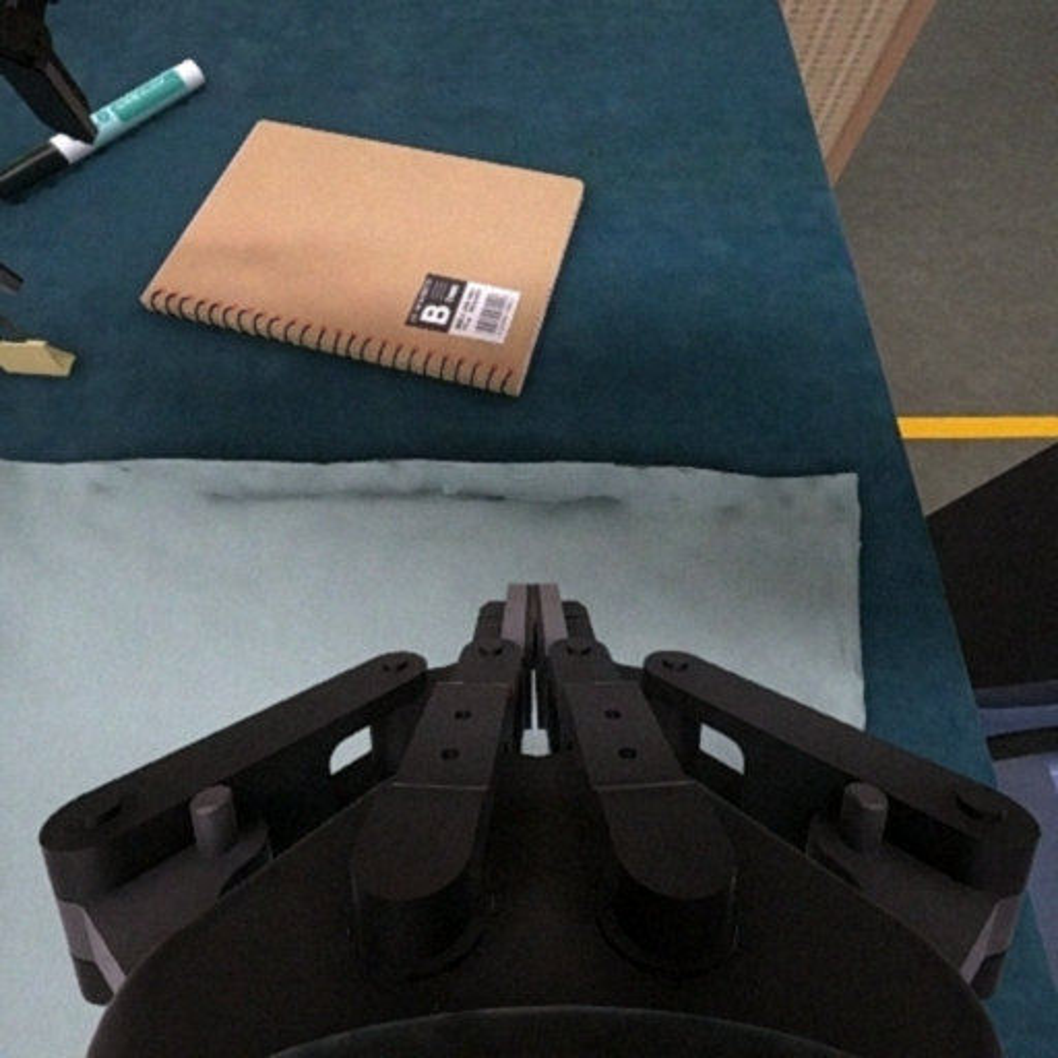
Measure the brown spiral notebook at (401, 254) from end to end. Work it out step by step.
Physical size ≈ 21.0 cm
Edges: (200, 207), (551, 289)
Size in pixels = √((551 − 200)² + (289 − 207)²) = 360 px
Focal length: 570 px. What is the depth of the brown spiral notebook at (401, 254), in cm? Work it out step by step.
Distance from the camera = focal length × physical size / size in pixels = 570 × 21.0 / 360 = 33.2 cm
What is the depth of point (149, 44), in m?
0.396
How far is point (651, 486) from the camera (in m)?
0.271
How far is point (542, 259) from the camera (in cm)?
31.9
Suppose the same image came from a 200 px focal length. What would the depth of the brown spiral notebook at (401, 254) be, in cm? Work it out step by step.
Distance from the camera = focal length × physical size / size in pixels = 200 × 21.0 / 360 = 11.7 cm
